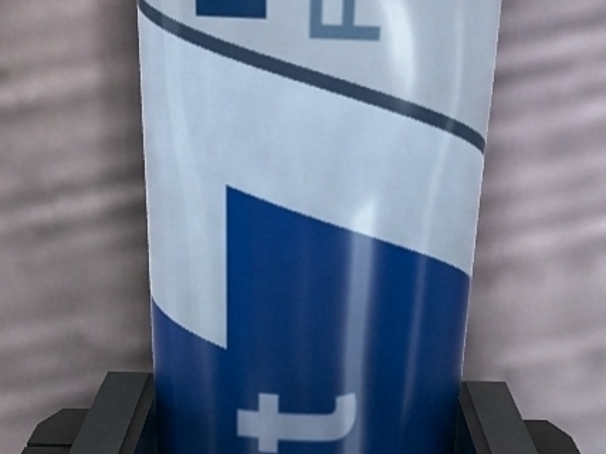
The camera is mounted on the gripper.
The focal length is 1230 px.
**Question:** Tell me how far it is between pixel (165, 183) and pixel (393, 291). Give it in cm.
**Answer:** 2.8

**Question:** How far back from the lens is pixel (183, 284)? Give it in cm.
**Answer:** 13.9

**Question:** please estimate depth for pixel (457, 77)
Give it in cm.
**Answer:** 13.5

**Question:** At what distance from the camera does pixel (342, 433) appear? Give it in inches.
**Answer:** 5.4

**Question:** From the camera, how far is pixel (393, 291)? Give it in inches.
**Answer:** 5.4

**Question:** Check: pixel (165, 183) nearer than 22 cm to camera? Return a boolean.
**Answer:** True

